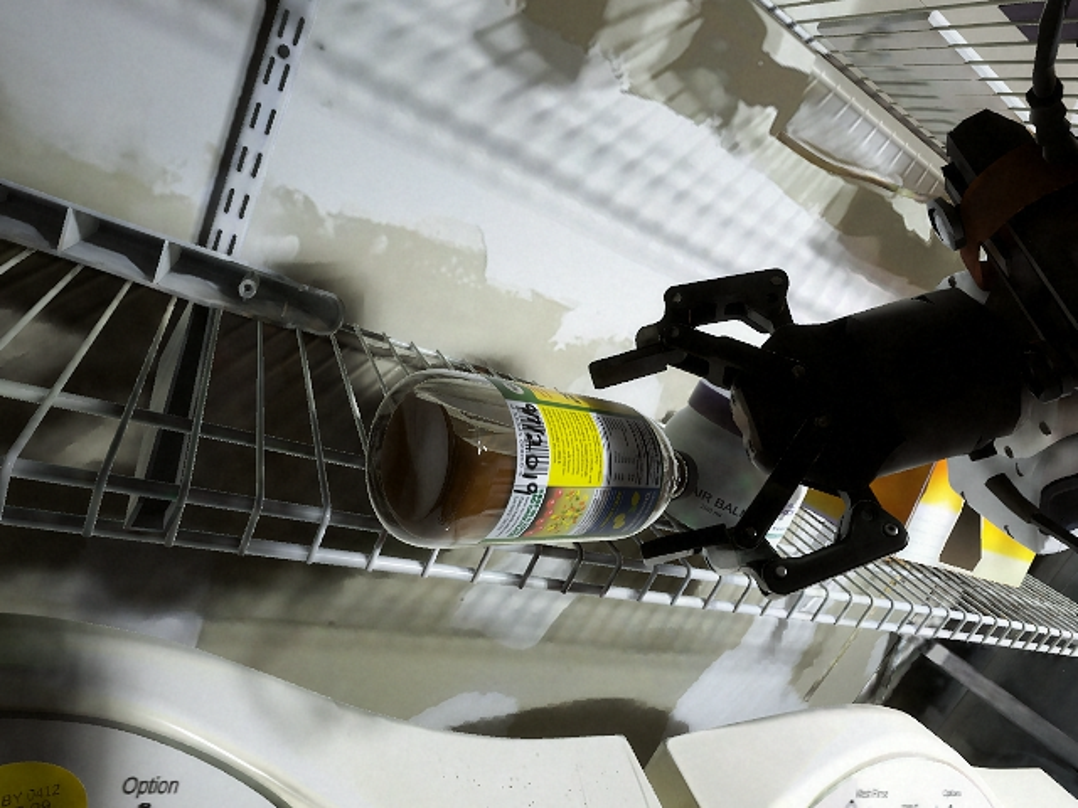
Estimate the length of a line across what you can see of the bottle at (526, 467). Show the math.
Actual size ≈ 6.5 cm
Edge pixels: (526, 383), (526, 543)
Size in the image = 543 − 383 = 160 px
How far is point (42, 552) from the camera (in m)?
0.529
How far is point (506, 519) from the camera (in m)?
0.234
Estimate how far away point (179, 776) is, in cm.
31.9
